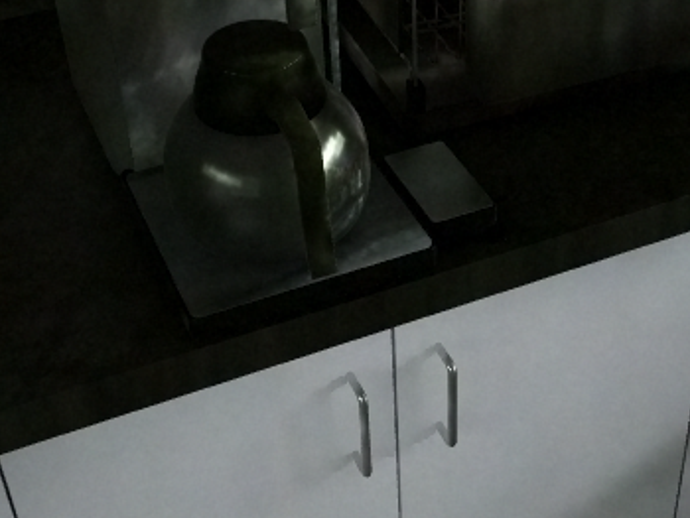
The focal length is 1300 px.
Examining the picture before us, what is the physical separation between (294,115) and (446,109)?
0.28 metres

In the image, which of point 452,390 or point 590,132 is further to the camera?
point 590,132

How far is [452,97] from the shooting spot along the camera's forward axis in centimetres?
127.7

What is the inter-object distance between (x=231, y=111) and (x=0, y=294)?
25.9 centimetres

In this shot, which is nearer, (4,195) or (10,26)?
(4,195)

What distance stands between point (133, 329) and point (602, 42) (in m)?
0.50

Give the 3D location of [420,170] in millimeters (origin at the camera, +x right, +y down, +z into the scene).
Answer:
(67, -79, 1151)

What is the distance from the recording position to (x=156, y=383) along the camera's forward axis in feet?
3.39

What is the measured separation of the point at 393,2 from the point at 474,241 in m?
0.25

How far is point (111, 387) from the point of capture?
1.02 m

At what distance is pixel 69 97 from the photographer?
4.333ft

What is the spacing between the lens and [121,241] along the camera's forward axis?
1.14 meters

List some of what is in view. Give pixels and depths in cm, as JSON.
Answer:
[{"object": "dark grey rectangular block", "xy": [438, 197], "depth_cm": 111.9}, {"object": "coffee jug", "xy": [284, 199], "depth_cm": 102.0}]

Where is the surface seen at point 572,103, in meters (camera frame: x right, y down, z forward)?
(0.224, -0.153, 1.267)

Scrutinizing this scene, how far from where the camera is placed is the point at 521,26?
1139 millimetres

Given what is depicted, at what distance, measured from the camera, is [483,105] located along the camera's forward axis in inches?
48.64

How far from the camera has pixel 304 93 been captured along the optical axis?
1.01 m

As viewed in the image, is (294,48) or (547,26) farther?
(547,26)
